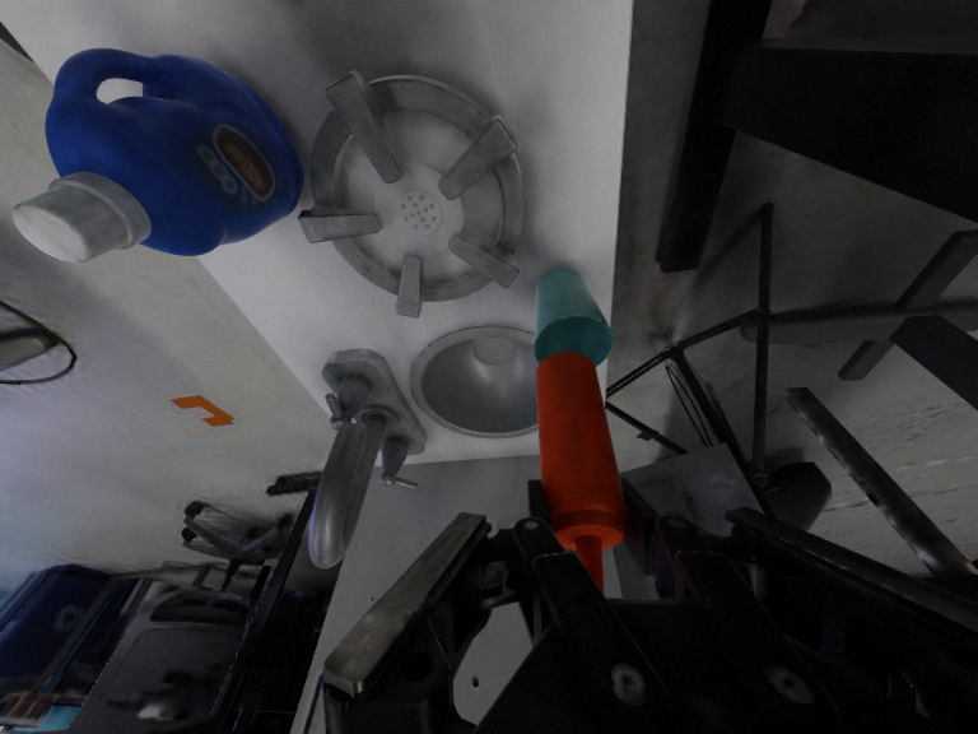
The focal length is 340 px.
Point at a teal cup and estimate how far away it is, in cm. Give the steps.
Pixel: (590, 333)
Edges: (535, 315), (604, 318)
Span in the image = sqrt((604 - 535)^2 + (318 - 315)^2) = 69 px
Real span ≈ 4.4 cm
Depth = focal length * real span / span in the image = 340 * 4.4 / 69 = 21.7 cm
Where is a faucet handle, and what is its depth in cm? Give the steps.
Pixel: (344, 412)
Edges: (331, 416), (369, 378)
Span in the image = sqrt((369 - 331)^2 + (416 - 378)^2) = 54 px
Real span ≈ 4.9 cm
Depth = focal length * real span / span in the image = 340 * 4.9 / 54 = 30.9 cm
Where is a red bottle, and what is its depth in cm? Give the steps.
Pixel: (573, 454)
Edges: (552, 355), (603, 577)
Span in the image = sqrt((603 - 552)^2 + (577 - 355)^2) = 228 px
Real span ≈ 10.4 cm
Depth = focal length * real span / span in the image = 340 * 10.4 / 228 = 15.5 cm
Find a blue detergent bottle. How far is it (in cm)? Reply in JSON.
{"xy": [228, 139], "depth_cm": 15.2}
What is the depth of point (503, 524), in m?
0.125
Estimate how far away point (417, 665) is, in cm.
6.8
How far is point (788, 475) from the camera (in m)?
1.120
